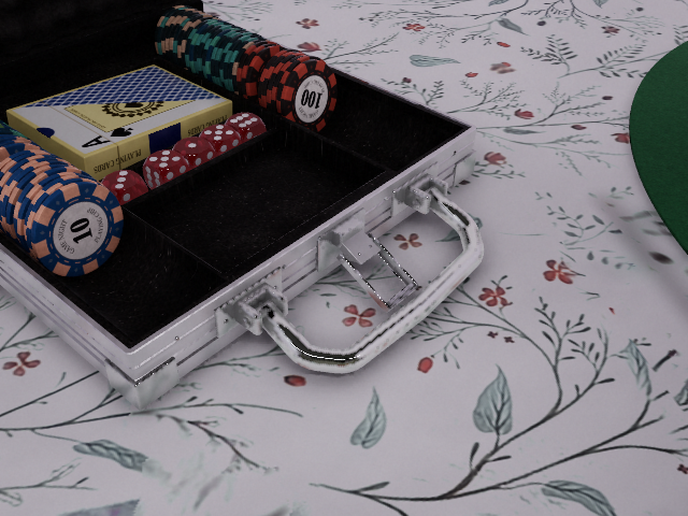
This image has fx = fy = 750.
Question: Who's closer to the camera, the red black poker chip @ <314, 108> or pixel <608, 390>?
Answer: pixel <608, 390>

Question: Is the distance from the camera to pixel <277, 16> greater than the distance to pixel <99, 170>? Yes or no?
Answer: Yes.

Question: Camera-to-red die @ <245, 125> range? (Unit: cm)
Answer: 37.7

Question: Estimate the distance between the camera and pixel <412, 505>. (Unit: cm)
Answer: 23.7

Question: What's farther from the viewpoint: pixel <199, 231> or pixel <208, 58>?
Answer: pixel <208, 58>

